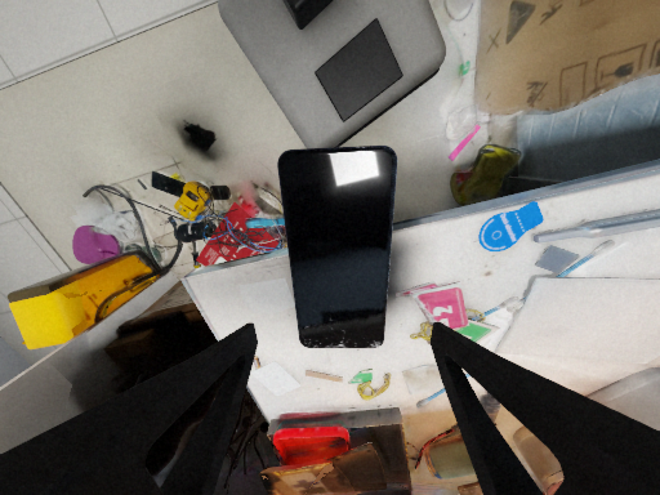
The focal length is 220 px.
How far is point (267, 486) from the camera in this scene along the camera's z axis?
0.842 feet

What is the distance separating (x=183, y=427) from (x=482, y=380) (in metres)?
1.017

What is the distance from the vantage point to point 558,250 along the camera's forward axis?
0.518ft

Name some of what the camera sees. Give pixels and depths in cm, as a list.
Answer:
- black phone (348, 226): 15.0 cm
- white sheet (602, 312): 17.6 cm
- blue dust absorber sticker (502, 232): 15.5 cm
- yellow bag (480, 175): 81.7 cm
- grey screwdriver (623, 227): 14.1 cm

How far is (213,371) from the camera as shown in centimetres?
7.6

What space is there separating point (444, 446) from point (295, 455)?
6.84 inches

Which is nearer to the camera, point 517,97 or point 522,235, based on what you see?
point 522,235

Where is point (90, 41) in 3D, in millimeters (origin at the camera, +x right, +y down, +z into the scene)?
(-840, -722, 757)

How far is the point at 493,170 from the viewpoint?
0.808 m

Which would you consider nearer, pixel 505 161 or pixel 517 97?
pixel 517 97

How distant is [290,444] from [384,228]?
27.1cm

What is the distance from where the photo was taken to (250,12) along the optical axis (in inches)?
22.12

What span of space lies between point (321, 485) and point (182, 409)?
30.6 centimetres

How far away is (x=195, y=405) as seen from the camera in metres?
0.750

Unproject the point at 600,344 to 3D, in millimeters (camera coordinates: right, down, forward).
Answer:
(239, 86, 191)

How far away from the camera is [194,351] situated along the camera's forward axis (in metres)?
0.860

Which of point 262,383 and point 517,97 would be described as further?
point 517,97

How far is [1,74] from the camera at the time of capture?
0.805 m
